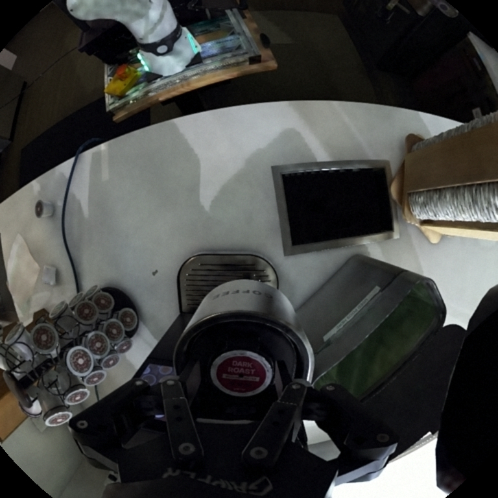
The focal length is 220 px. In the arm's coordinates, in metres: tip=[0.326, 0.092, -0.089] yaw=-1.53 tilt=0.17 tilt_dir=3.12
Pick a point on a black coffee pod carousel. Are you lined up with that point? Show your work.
Black coffee pod carousel: pixel (39, 371)
Where the gripper would land: (237, 364)
Error right in the image: about -0.325 m
Error up in the image: about -0.108 m
Image right, in the arm's axes = (cos(yaw), sin(yaw)) = (cos(-1.53), sin(-1.53)) = (0.041, -0.999)
Image up, in the arm's axes = (-sin(yaw), cos(yaw)) = (0.999, 0.041)
Move = error right * image right + error up * image up = -0.325 * (0.041, -0.999) + (-0.108) * (0.999, 0.041) = (-0.121, 0.320) m
Target = tip + move = (0.326, 0.092) + (-0.121, 0.320) = (0.205, 0.412) m
Distance to move = sqrt((-0.121)^2 + 0.320^2) = 0.342 m
Lined up (within 0.02 m)? 0.342 >= 0.02, so no
